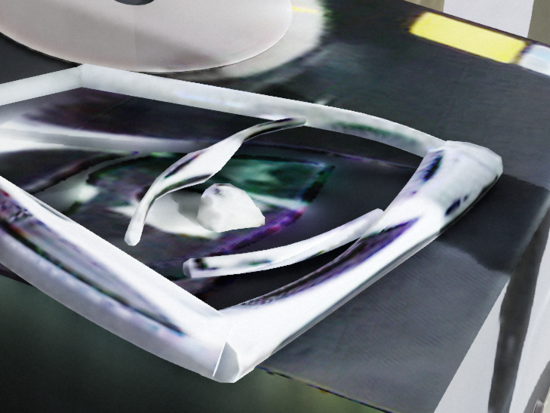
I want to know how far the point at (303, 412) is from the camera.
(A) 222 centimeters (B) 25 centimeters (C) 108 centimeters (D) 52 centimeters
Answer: D
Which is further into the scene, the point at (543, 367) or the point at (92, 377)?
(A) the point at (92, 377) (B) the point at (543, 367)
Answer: B
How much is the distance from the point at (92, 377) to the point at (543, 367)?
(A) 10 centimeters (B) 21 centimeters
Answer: B
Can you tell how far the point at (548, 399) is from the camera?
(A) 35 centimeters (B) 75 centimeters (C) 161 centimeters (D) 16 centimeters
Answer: B
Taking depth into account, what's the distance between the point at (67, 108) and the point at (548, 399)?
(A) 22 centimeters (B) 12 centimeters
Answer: A
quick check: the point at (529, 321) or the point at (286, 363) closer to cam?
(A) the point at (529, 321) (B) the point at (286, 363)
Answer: B
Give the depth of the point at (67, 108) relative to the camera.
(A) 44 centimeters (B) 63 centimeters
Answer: B
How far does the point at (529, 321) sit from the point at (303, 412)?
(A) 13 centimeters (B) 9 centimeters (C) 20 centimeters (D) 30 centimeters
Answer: A
